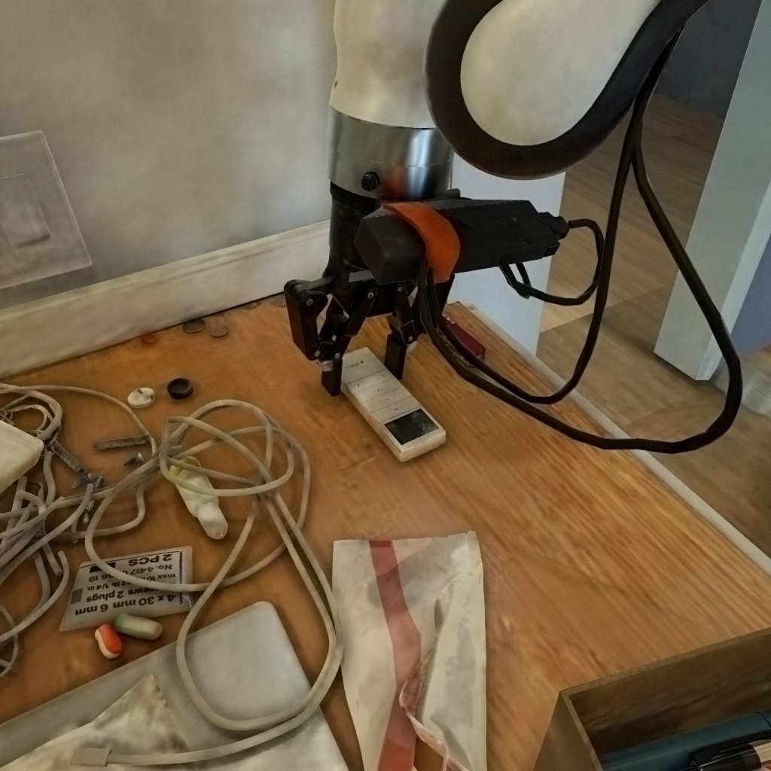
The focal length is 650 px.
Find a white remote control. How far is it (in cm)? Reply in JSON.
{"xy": [384, 412], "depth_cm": 52.8}
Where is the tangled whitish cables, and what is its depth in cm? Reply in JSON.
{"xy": [317, 692], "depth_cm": 35.8}
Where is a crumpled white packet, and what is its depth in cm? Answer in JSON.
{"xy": [411, 611], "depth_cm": 39.6}
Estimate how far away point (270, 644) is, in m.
0.385
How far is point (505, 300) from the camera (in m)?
0.706
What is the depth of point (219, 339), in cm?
63.3
